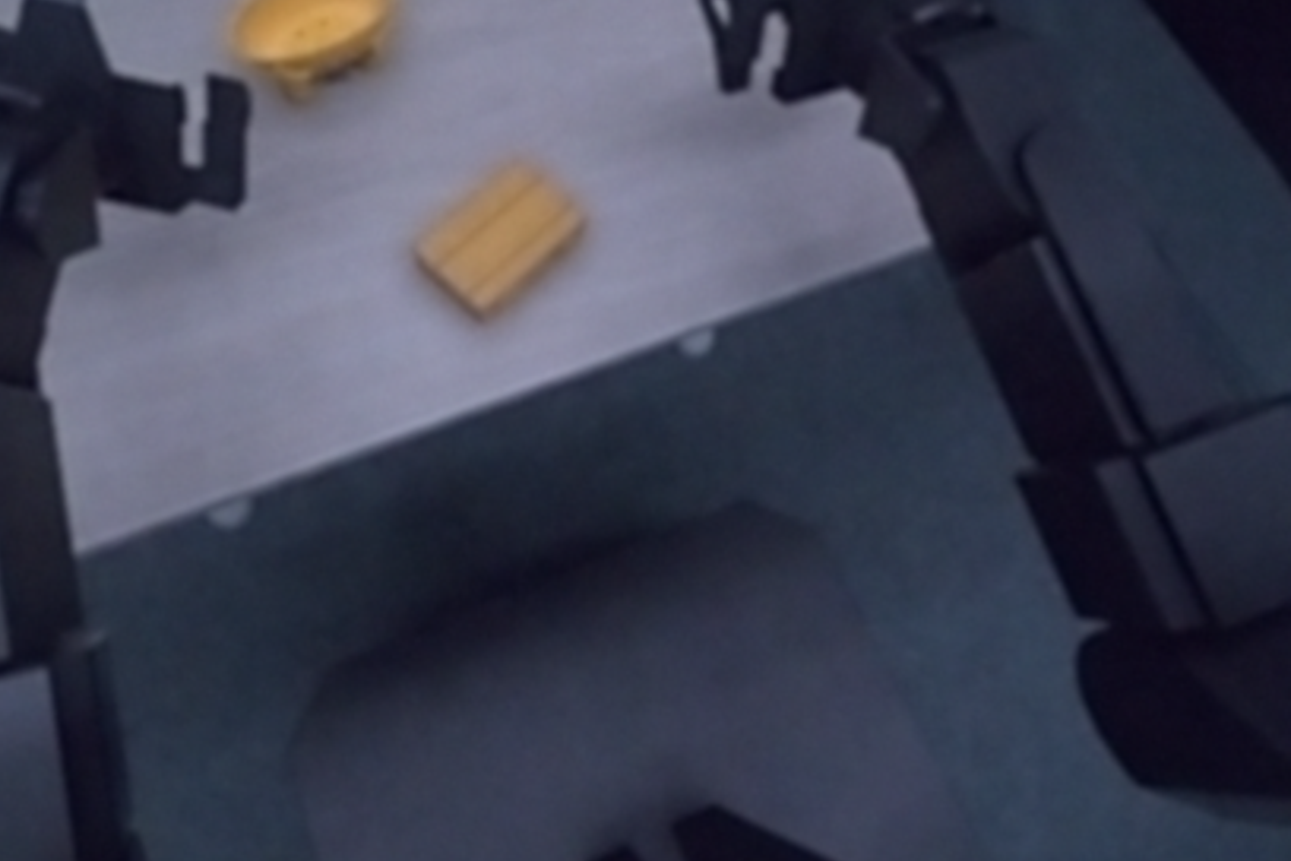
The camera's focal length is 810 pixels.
### Teleop here, how wide is the orange rectangular block so I can set the jaws? I need it in centimetres. Roughly is fine.
7 centimetres

### Please, the length of the orange rectangular block? I need it in centimetres. Roughly is fine.
11 centimetres

### So how far is the orange rectangular block located at (520,210) from the yellow bowl located at (302,17)? I need it in centimetres. Roughly is fine.
23 centimetres

